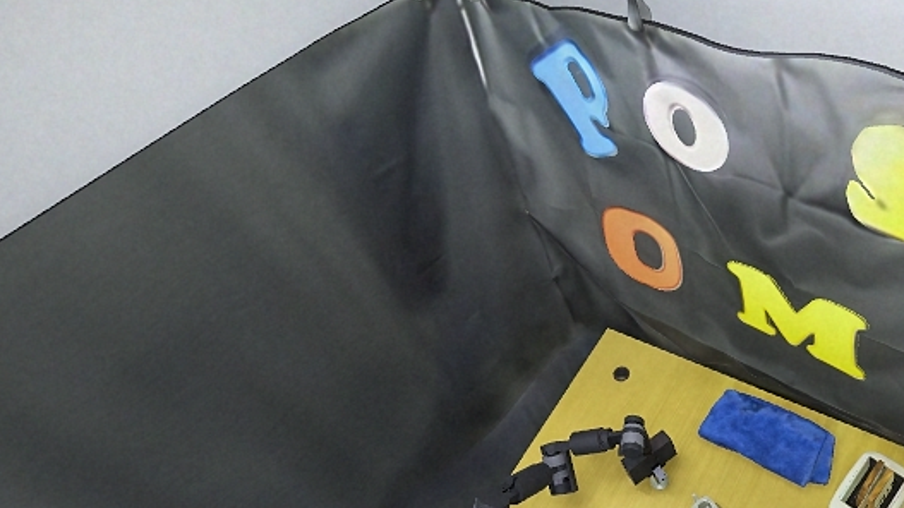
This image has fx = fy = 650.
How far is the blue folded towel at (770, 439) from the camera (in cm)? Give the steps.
True span ≈ 19.0 cm
Edge pixels: (759, 464), (785, 410)
Span in pixels = sqrt((785 - 759)^2 + (464 - 410)^2) = 60 px
Depth = focal length * true span / span in pixels = 650 * 19.0 / 60 = 205.8 cm
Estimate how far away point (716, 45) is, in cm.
125.1
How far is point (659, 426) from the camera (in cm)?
213.0
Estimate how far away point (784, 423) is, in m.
1.978
